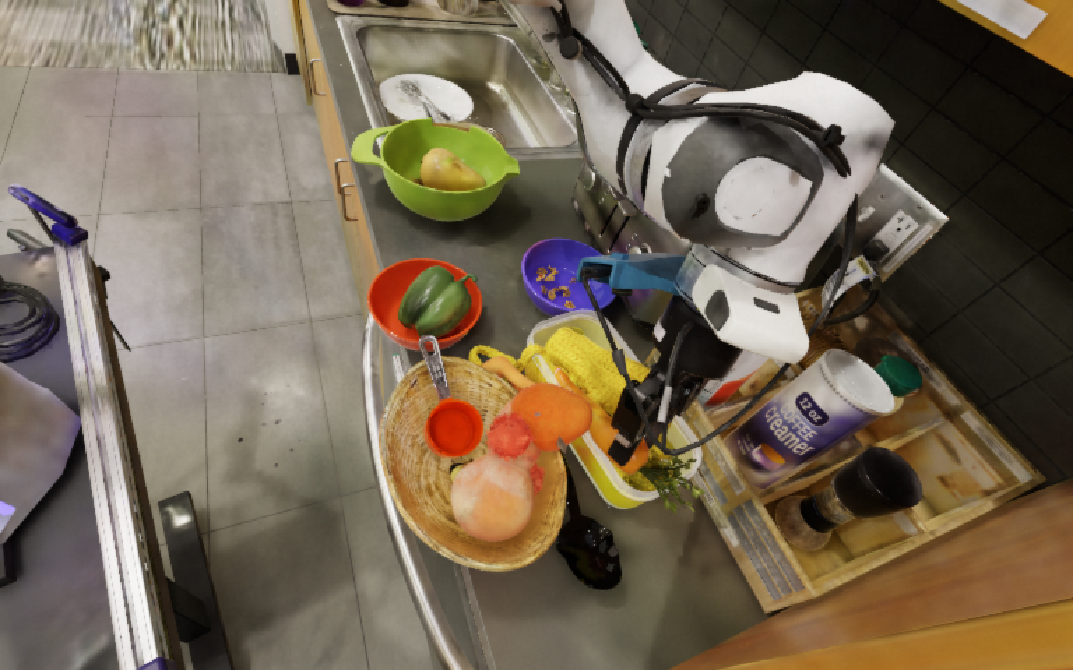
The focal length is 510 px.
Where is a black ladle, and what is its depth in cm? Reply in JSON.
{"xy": [579, 552], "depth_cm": 52.4}
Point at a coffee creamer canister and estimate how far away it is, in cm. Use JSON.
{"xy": [811, 404], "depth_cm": 49.8}
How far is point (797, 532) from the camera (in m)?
0.560
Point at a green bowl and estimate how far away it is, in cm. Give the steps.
Pixel: (489, 158)
Opposite edges: (396, 124), (488, 206)
Apparent size = √((488 - 396)² + (206 - 124)²) = 123 px
Physical size ≈ 19.6 cm
Depth = focal length · physical size / apparent size = 510 · 19.6 / 123 = 81.3 cm
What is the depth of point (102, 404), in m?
0.499
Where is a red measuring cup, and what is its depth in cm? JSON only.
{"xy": [456, 437], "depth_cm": 55.9}
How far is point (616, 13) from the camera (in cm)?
34.4
